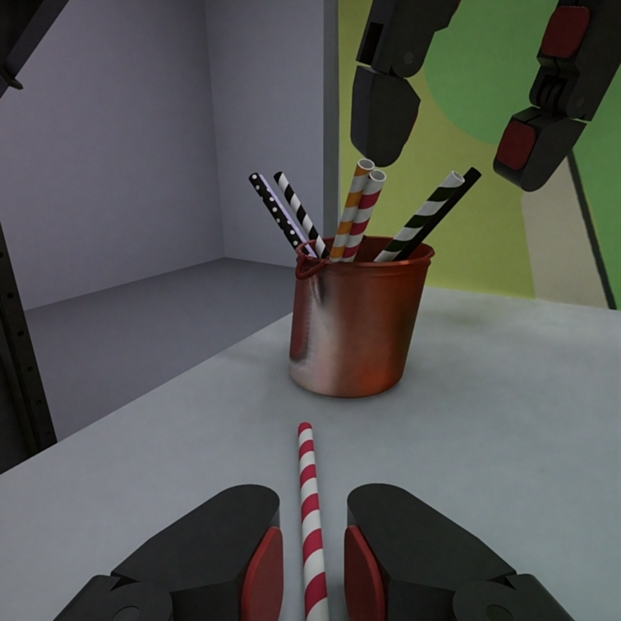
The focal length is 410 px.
Operator: Looking at this photo, what's the depth of the red container at [363, 324] in inches? Number only.
Robot: 10.9
Operator: Looking at this photo, what's the depth of the dark green striped straw at [432, 204] in inches? Number only.
Robot: 9.3
Operator: Looking at this photo, what's the depth of the black dotted straw at [264, 193] in inches? Number only.
Robot: 12.9
Operator: Looking at this photo, what's the depth of the spot at [60, 411] in inches? Number only.
Robot: 62.7
Operator: Looking at this photo, what's the depth of the orange striped straw at [339, 239] in inches? Number only.
Robot: 9.8
Operator: Looking at this photo, what's the depth of the spot at [453, 531] in inches? Number only.
Robot: 5.1
Operator: Please determine whether the spot at [305, 492] is closer to the camera than the spot at [351, 356]. Reply YES or NO.
Robot: YES.
